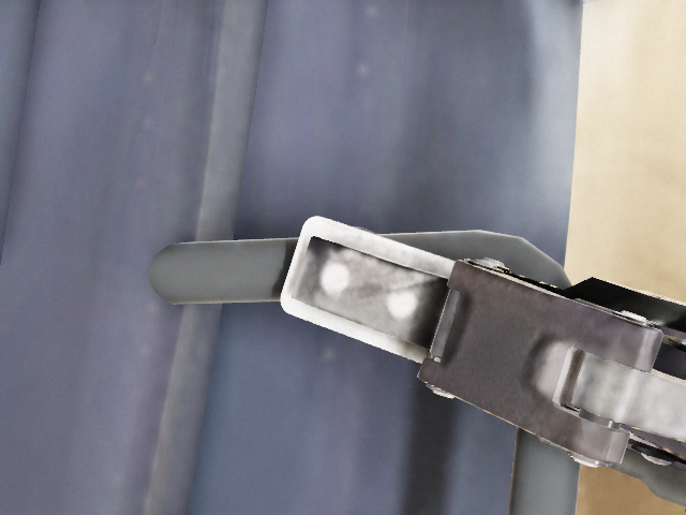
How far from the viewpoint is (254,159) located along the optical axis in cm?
52.7

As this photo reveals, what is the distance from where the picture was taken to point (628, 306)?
42.6cm

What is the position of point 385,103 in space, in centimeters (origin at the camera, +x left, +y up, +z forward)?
(-1.0, 3.7, 52.4)

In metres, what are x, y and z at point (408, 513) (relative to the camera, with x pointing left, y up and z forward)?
(-0.016, -0.062, 0.530)

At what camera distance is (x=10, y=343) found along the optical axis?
0.491 metres

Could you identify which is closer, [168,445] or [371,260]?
[371,260]

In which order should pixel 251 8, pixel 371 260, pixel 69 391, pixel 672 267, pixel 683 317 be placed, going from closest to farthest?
pixel 683 317 < pixel 371 260 < pixel 69 391 < pixel 251 8 < pixel 672 267

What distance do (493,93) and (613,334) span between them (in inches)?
6.96

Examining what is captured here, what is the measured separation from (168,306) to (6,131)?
0.177 ft

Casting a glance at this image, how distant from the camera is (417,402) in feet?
1.744

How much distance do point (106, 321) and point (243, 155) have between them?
0.208ft

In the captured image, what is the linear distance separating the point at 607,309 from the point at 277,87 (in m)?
0.127

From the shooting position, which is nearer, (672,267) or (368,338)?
(368,338)

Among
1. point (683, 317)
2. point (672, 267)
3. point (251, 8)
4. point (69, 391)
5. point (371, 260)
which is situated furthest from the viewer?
point (672, 267)

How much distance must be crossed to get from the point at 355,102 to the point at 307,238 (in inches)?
2.69

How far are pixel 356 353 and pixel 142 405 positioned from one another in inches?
2.28

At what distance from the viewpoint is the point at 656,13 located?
2.039ft

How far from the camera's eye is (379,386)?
0.522 metres

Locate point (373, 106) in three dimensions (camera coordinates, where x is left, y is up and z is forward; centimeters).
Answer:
(-0.7, 3.6, 52.3)

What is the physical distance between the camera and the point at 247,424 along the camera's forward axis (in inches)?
20.41

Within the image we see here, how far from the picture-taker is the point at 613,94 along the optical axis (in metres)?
0.622

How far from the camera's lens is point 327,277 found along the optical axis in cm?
45.3

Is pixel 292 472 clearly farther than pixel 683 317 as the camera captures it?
Yes
